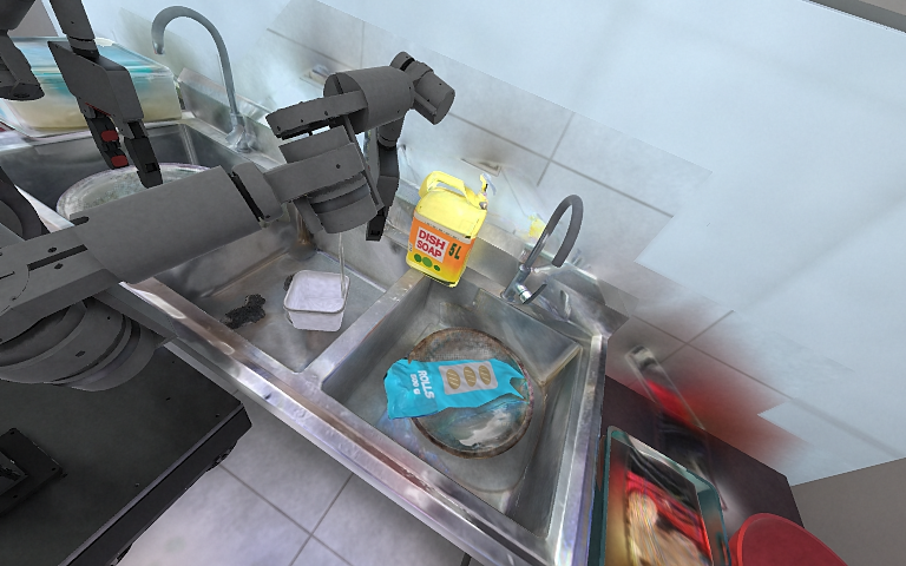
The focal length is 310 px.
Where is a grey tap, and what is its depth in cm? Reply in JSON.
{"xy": [171, 11], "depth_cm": 80.9}
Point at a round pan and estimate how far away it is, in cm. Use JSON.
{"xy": [478, 441], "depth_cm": 81.9}
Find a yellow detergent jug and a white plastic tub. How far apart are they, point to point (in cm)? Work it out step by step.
Yellow detergent jug: at (431, 234), depth: about 85.0 cm
White plastic tub: at (309, 301), depth: about 106.8 cm
Gap across the image: about 47.7 cm
Depth gap = 106.8 - 85.0 = 21.8 cm
Total distance = sqrt(gap across the image^2 + depth gap^2) = sqrt(47.7^2 + 21.8^2) = 52.4 cm
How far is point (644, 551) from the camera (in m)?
0.649
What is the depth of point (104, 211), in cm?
26.7
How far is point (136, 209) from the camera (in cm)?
27.4
